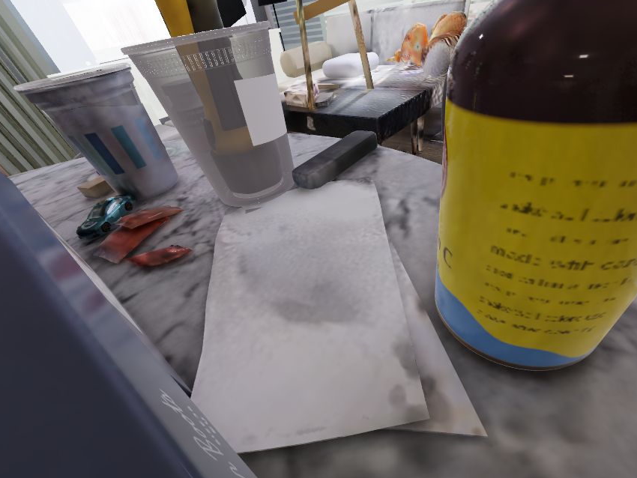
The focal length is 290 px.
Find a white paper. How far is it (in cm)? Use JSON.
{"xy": [299, 297], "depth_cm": 18.4}
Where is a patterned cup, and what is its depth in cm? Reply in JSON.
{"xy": [118, 133], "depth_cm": 29.4}
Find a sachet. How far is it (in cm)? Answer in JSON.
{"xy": [139, 216], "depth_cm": 28.6}
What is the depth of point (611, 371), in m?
0.131
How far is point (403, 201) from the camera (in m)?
0.263
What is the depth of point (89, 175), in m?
0.437
